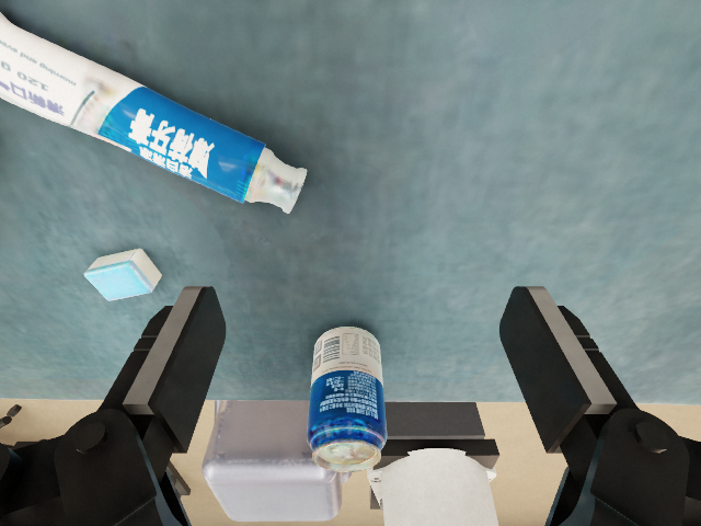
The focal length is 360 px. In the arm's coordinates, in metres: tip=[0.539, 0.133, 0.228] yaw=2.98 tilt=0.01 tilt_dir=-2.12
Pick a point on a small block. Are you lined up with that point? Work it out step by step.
Small block: at (104, 276)
Where the gripper would land: (355, 126)
Gap right in the image: about -0.198 m
Gap up in the image: about -0.110 m
Image right, in the arm's axes = (cos(yaw), sin(yaw)) = (cos(2.98), sin(2.98)) = (-0.987, 0.161)
Image up, in the arm's axes = (-sin(yaw), cos(yaw)) = (-0.161, -0.987)
Move = gap right * image right + gap up * image up = -0.198 * (-0.987, 0.161) + (-0.110) * (-0.161, -0.987) = (0.213, 0.077) m
New position = tip + move = (0.539, 0.133) + (0.213, 0.077) = (0.752, 0.210) m
Distance to move = sqrt(0.213^2 + 0.077^2) = 0.226 m
Lined up (within 0.02 m)? 0.226 >= 0.02, so no
